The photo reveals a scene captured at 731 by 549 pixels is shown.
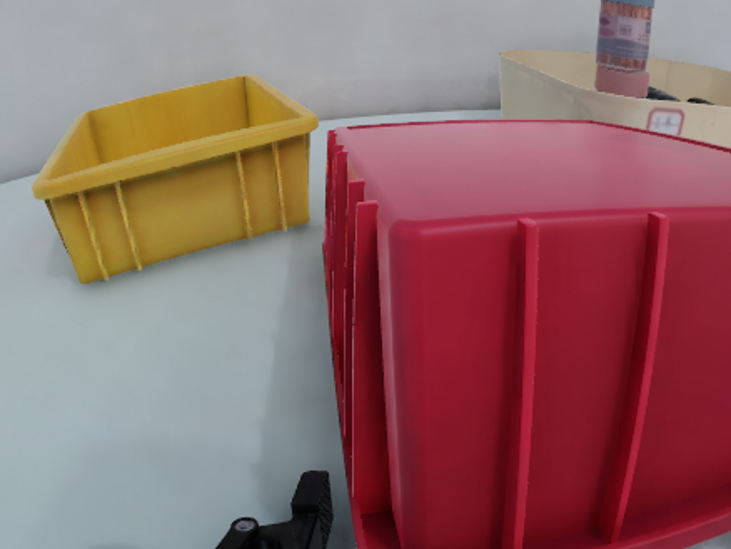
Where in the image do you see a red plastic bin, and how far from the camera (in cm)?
[583,406], 8.5 cm

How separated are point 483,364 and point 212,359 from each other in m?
0.18

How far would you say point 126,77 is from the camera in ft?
1.74

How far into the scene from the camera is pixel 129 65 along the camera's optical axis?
52.3 centimetres

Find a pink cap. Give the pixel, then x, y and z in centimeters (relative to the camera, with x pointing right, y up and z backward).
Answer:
(625,80), at (21.8, 17.3, -39.5)

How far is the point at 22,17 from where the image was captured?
466mm

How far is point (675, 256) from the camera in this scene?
0.08 metres

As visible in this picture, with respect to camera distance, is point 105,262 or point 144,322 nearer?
point 144,322

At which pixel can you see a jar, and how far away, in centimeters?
(628, 35), 37.6 centimeters

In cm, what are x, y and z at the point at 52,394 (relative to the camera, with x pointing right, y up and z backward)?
(-15.3, -5.4, -22.0)

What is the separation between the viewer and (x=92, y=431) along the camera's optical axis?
0.652 feet

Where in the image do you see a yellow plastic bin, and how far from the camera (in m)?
[187,157], 0.283 m

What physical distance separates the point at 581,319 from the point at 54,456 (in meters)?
0.21

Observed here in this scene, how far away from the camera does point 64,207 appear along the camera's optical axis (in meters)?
0.28

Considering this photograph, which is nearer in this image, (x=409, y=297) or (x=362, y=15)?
(x=409, y=297)

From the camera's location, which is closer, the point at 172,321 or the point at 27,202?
the point at 172,321

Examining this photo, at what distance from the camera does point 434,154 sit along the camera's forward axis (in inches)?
6.09

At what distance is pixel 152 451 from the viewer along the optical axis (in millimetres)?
188

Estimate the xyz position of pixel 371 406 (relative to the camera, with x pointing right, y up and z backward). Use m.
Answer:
(0.001, -0.026, -0.102)

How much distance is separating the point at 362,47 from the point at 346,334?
1.671 feet

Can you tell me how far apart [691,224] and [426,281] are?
0.05 metres
